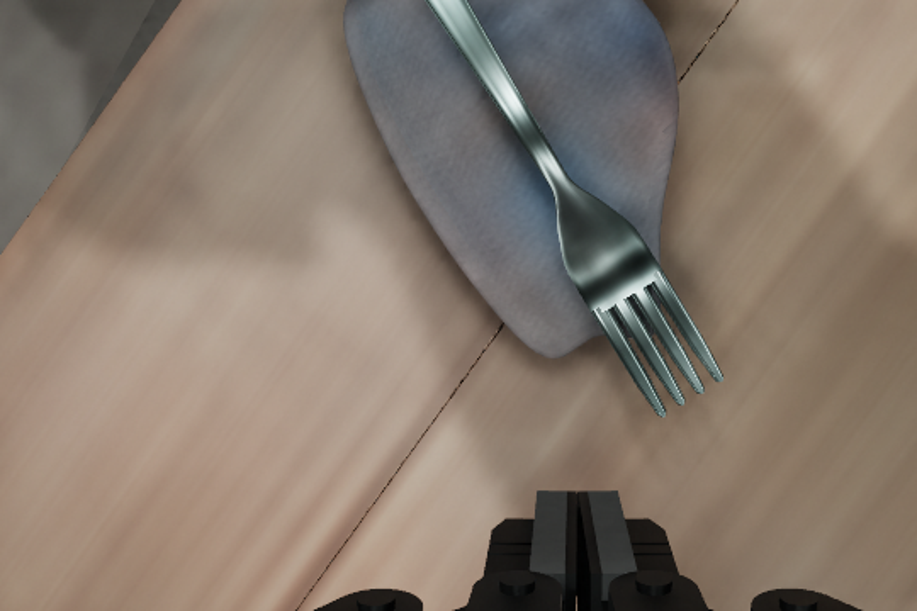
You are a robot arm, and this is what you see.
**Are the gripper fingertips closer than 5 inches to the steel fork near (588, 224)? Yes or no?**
No

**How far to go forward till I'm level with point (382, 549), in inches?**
6.7 inches

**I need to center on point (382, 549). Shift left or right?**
Left

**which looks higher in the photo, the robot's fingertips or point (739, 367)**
Point (739, 367)

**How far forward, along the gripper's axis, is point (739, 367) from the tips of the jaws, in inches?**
6.9 inches

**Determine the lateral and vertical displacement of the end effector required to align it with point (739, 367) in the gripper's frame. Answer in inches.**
Right: 2.2 inches, then down: 0.5 inches

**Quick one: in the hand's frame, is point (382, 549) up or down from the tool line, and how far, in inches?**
Down: 2.7 inches

